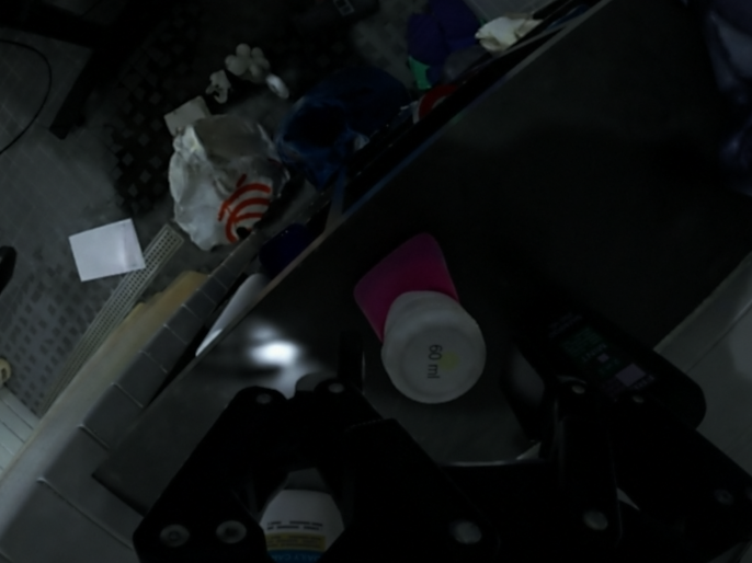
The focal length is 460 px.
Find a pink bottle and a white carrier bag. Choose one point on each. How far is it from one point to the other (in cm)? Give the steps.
Pink bottle: at (396, 294), depth ≈ 20.1 cm
White carrier bag: at (231, 191), depth ≈ 90.8 cm
Gap across the image ≈ 38.0 cm
Depth gap = 90.8 − 20.1 = 70.7 cm
Distance = √(gap across the image² + depth gap²) = √(38.0² + 70.7²) = 80.3 cm
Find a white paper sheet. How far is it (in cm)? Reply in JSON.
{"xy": [114, 245], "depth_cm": 115.6}
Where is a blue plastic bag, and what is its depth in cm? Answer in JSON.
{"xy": [334, 126], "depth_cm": 95.0}
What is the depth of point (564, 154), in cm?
23.6
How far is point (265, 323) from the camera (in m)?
0.27
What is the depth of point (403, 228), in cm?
25.2
